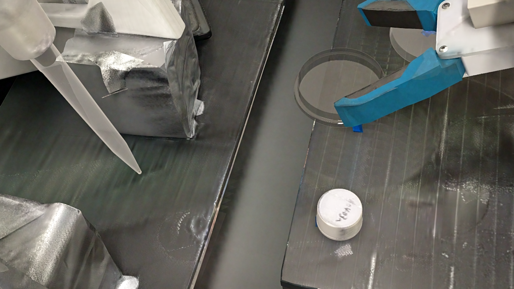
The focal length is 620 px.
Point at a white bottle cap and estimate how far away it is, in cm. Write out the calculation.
Pixel: (340, 214)
Opposite edges: (339, 188), (339, 240)
Size in the image = 240 − 188 = 52 px
Physical size ≈ 4.5 cm
Distance = focal length × physical size ÷ size in the image = 620 × 4.5 ÷ 52 = 53.7 cm
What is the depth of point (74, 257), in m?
0.454
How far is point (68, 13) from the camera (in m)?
0.548
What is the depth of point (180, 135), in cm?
61.5
